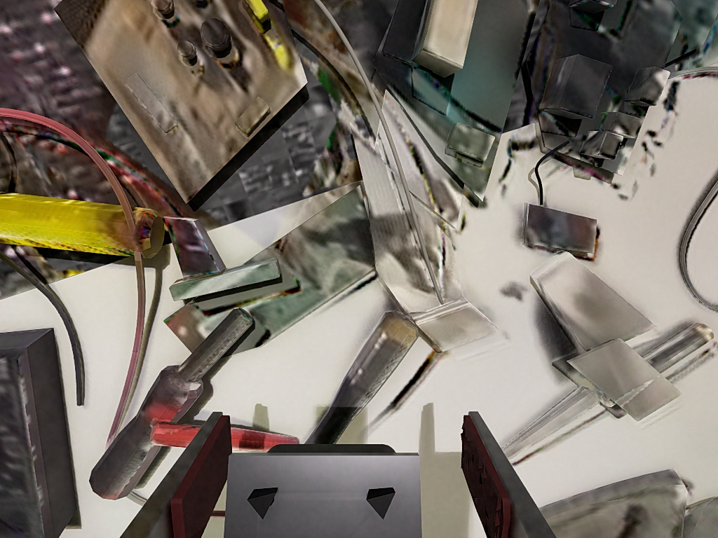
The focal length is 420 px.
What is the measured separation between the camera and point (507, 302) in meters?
0.230

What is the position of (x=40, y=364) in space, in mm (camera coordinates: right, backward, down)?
(-151, -199, 45)

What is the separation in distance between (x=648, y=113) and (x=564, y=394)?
160 mm

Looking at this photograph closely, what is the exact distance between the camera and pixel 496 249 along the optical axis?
220 mm

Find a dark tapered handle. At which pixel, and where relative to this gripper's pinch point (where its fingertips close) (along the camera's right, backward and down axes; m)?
[398, 335], offset (0.024, -0.051, -0.031)

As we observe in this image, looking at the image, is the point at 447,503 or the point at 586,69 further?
the point at 447,503

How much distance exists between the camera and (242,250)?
0.206 meters

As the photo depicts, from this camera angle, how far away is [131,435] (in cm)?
20.5

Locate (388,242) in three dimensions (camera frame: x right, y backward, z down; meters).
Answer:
(0.014, -0.206, -0.013)

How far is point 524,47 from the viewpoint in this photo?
0.608ft

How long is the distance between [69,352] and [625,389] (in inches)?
11.73

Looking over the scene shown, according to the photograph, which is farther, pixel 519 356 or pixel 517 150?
pixel 519 356

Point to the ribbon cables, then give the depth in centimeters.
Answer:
(435, 281), 21.2 centimeters

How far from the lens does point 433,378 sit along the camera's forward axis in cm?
24.0

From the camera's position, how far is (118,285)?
205 mm

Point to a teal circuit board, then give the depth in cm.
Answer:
(424, 41), 15.7 cm

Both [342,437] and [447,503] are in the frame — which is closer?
[342,437]

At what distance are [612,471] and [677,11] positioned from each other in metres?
0.264

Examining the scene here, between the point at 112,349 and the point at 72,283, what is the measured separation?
0.126 feet

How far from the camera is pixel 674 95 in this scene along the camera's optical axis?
0.206 meters
